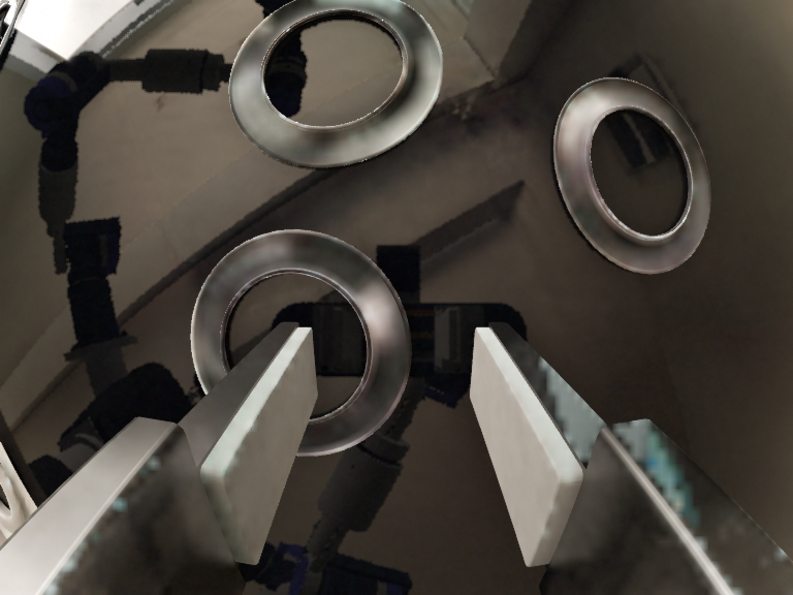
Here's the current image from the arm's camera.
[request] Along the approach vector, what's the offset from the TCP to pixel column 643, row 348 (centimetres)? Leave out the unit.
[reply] 1.9
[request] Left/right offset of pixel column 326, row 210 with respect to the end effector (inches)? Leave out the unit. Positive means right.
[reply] -0.7
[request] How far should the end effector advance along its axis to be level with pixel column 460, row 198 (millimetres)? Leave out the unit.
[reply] 28
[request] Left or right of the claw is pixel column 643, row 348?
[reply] right
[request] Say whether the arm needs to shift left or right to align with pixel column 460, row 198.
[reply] right
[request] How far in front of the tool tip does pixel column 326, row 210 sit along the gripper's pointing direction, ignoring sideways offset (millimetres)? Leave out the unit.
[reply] 28
